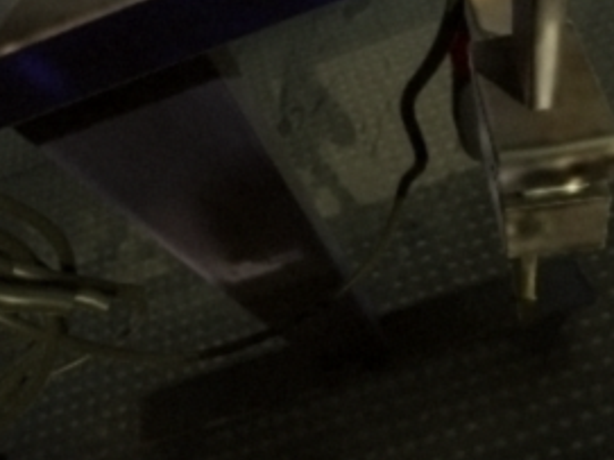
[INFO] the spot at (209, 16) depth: 0.086m
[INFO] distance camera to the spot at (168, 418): 0.722m
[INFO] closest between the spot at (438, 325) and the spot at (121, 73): The spot at (121, 73)
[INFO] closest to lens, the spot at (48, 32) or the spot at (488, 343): The spot at (48, 32)
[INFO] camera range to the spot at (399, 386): 0.757m
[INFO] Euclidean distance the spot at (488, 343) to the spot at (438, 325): 0.116m
